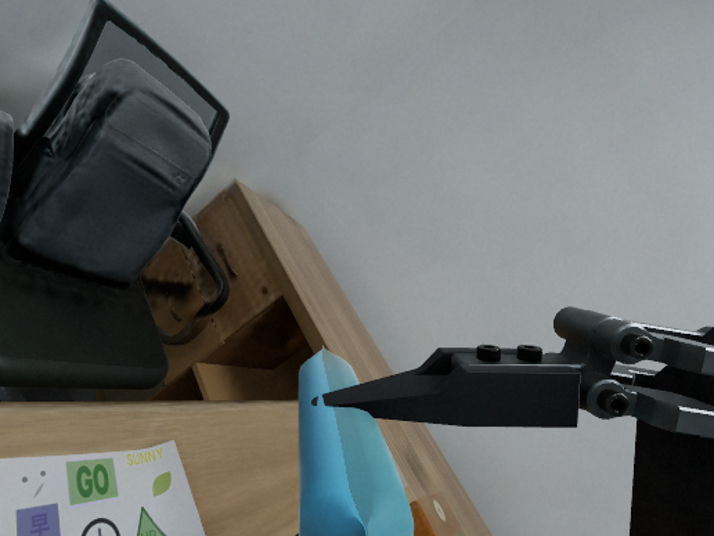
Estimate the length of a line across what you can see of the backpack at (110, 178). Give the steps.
Real size ≈ 45.7 cm
Edge pixels: (41, 269), (175, 94)
Apparent size = √((175 - 41)² + (269 - 94)²) = 220 px
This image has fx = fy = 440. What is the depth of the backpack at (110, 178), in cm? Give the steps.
Depth = focal length × real size / apparent size = 440 × 45.7 / 220 = 91.4 cm
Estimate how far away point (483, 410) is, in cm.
9.9
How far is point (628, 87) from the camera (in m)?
1.32
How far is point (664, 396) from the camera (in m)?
0.10
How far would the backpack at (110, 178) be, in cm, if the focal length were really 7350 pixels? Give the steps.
Depth = focal length × real size / apparent size = 7350 × 45.7 / 220 = 1526.8 cm
